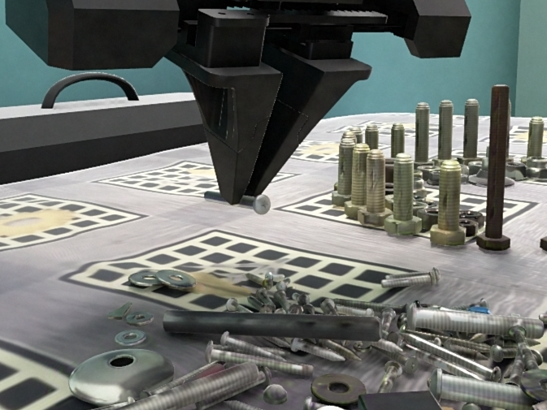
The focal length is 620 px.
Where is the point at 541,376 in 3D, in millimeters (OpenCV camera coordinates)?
(72, 46, 175)

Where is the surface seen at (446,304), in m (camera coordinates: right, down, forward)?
(0.070, 0.040, 0.260)

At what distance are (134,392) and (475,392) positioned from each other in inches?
3.75

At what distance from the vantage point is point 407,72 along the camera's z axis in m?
1.780

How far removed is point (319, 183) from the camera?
49.3 cm

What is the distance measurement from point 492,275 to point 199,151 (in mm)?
417

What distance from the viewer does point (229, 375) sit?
0.589 ft

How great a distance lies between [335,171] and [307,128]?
28.5 centimetres

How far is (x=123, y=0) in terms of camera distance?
0.577 ft

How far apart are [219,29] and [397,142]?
313 millimetres

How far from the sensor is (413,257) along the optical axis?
319mm

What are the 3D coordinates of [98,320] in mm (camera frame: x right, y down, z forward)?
(-66, 43, 234)

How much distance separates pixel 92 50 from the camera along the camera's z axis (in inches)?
6.91

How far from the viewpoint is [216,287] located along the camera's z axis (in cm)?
27.6

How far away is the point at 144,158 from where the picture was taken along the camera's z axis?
0.616 meters

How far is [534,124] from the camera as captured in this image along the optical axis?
0.509 metres
